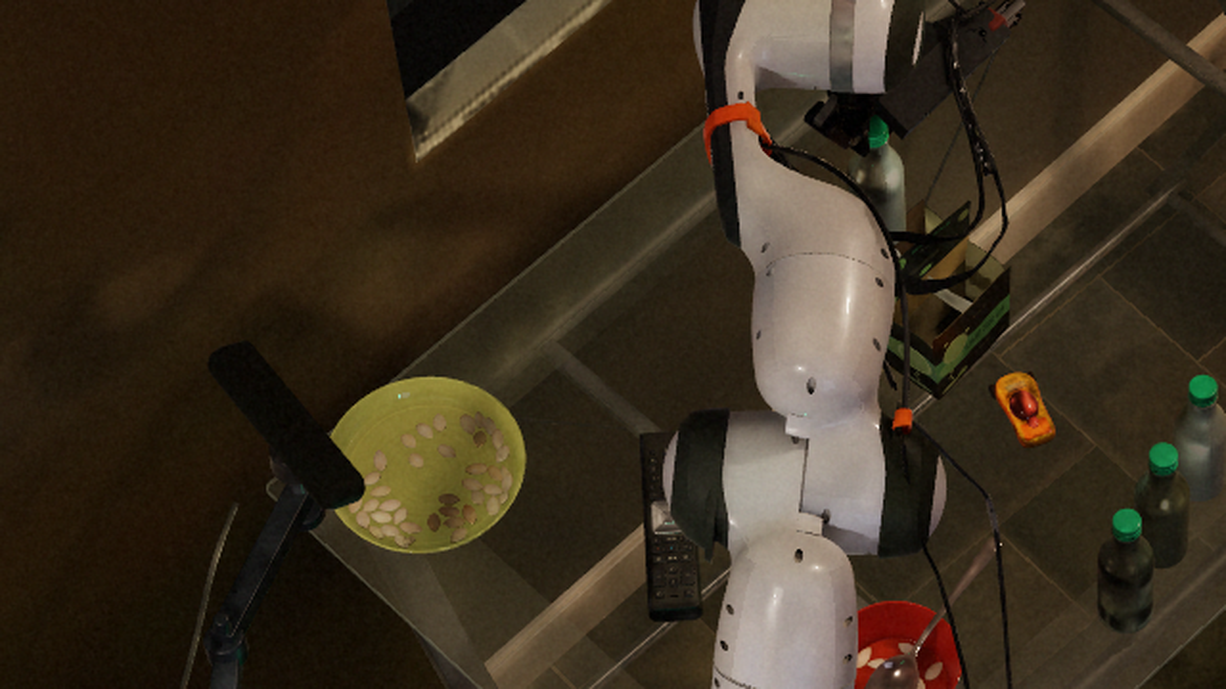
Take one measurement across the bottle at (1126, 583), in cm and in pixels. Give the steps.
Physical size ~ 4.8 cm
Edge pixels: (1098, 583), (1152, 583)
Size in the image = 1152 - 1098 = 54 px
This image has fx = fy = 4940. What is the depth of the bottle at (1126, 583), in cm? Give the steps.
Depth = focal length * physical size / size in the image = 4940 * 4.8 / 54 = 439.1 cm
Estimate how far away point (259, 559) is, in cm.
400.9
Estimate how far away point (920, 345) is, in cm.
445.6
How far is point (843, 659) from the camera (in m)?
3.793
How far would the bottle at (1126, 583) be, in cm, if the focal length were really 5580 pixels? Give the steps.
Depth = focal length * physical size / size in the image = 5580 * 4.8 / 54 = 496.0 cm
